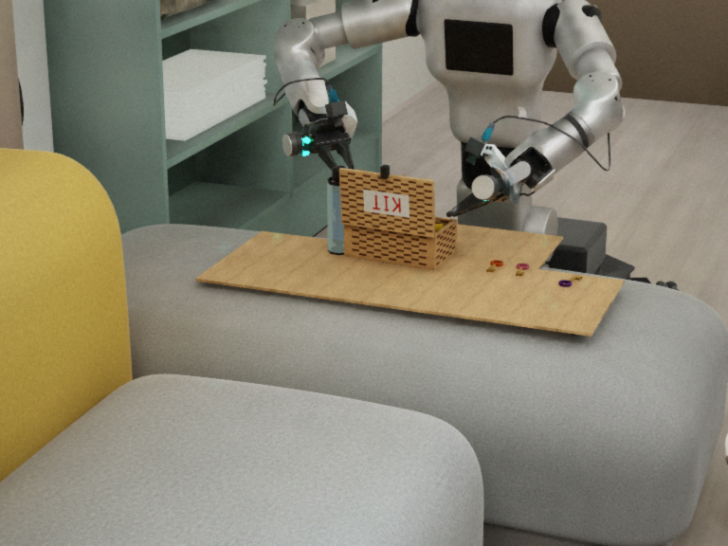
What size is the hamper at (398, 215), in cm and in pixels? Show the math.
Physical size ≈ 22.6 cm
Endpoints: (327, 204), (456, 225)
Size in the image = √((456 - 327)² + (225 - 204)²) = 131 px
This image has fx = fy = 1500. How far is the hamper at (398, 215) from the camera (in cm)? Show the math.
Depth = focal length × physical size / size in the image = 1500 × 22.6 / 131 = 258.8 cm
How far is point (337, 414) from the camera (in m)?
2.077
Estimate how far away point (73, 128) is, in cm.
309.9
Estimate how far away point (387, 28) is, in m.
2.776
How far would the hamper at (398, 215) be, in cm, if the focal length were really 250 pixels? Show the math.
Depth = focal length × physical size / size in the image = 250 × 22.6 / 131 = 43.1 cm
